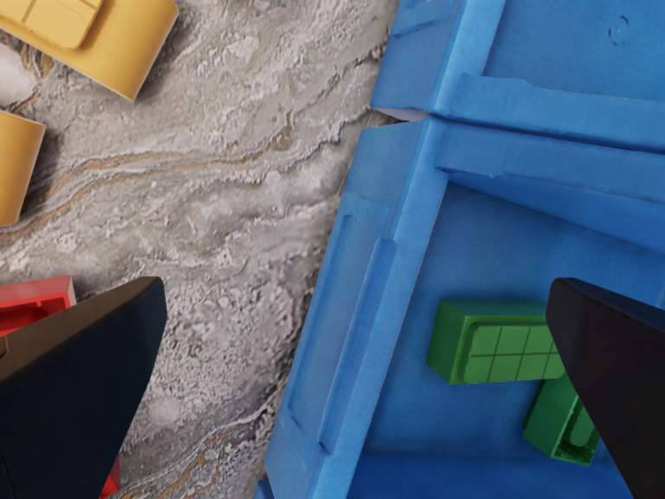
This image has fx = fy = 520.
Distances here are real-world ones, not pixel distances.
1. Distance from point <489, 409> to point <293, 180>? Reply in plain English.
About 15.7 centimeters apart.
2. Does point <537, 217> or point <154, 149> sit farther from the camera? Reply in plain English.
It would be point <537, 217>.
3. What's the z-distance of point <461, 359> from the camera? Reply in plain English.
That's 21.9 centimeters.
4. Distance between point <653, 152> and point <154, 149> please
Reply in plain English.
14.6 centimeters or so.
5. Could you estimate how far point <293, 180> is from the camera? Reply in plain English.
Point <293, 180> sits about 19.8 centimeters away.
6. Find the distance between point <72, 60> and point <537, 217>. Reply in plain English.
20.0 centimeters or so.
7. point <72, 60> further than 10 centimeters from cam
yes
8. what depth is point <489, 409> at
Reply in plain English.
Somewhere near 26.2 centimeters.
